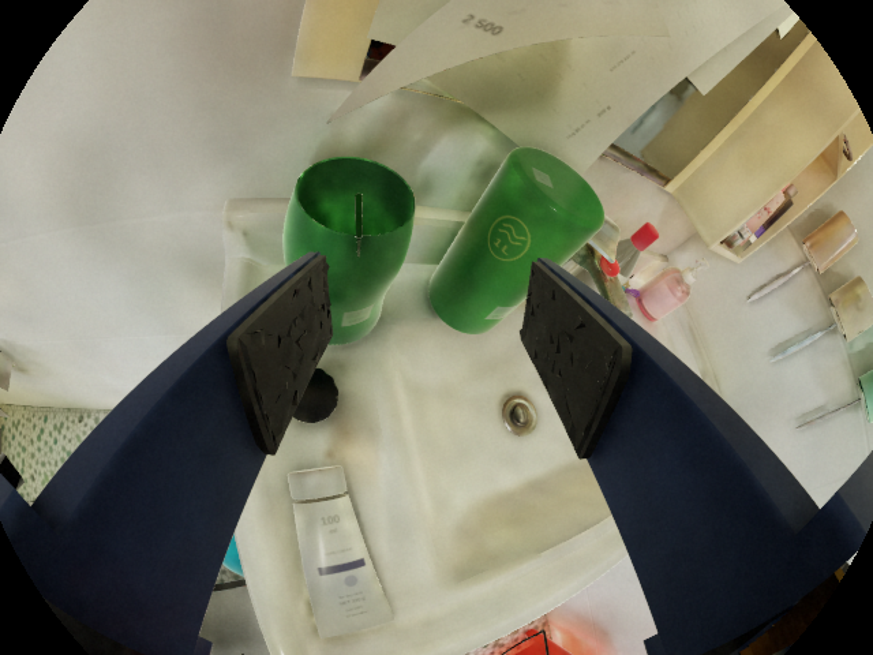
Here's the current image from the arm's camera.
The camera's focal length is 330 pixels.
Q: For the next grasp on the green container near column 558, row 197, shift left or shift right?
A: Right!
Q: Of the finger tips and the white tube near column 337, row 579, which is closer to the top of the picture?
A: The finger tips are nearer the top of the picture than the white tube near column 337, row 579.
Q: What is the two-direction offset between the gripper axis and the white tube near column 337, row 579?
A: Move the gripper 8 cm to the left and 25 cm down.
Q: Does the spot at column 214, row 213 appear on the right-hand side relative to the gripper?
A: no
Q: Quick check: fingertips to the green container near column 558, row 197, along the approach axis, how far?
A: Approximately 16 cm.
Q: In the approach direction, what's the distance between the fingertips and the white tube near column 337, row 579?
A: 1 cm more.
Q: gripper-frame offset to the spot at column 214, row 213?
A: In the gripper's frame, the offset from the fingertips to the spot at column 214, row 213 is 23 cm to the left, 2 cm up and 23 cm forward.
